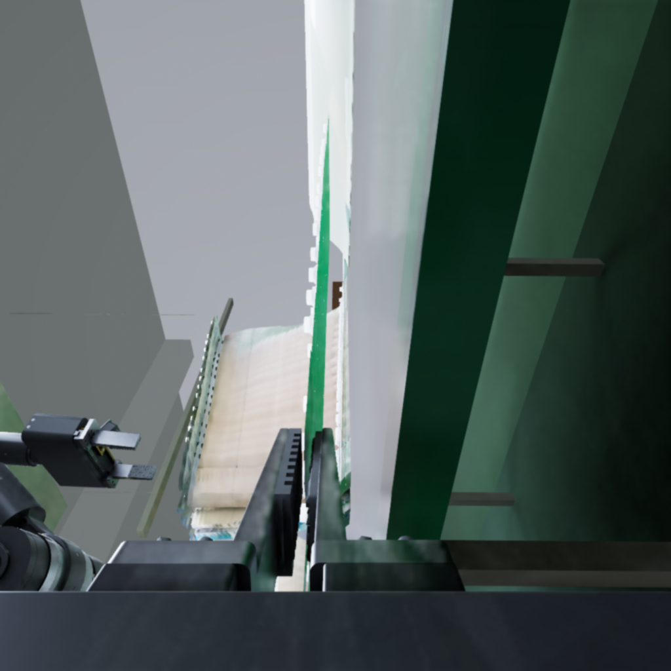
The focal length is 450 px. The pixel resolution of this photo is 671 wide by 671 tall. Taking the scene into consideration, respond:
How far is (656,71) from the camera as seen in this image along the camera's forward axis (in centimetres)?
111.0

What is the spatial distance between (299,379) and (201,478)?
0.23 metres

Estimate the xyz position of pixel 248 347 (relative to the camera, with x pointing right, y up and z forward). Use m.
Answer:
(-0.158, -0.022, 0.823)

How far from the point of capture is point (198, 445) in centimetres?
66.5

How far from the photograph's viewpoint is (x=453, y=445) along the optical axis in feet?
0.57

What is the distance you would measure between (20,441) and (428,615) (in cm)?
79.1

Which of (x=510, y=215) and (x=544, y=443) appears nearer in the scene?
(x=510, y=215)

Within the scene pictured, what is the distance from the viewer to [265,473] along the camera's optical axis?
4.78 inches

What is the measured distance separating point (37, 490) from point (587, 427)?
5.110ft

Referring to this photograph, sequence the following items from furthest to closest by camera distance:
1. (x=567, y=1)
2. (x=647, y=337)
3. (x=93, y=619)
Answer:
(x=647, y=337), (x=567, y=1), (x=93, y=619)

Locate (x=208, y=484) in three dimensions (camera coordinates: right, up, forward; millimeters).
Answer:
(-172, -202, 610)

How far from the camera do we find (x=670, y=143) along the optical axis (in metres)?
1.06

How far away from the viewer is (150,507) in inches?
73.02

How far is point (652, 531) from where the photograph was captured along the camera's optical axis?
1.11 m

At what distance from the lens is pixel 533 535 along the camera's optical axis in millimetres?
1774

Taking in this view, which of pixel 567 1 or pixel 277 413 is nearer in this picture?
pixel 567 1

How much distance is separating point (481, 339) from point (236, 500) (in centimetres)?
53.8
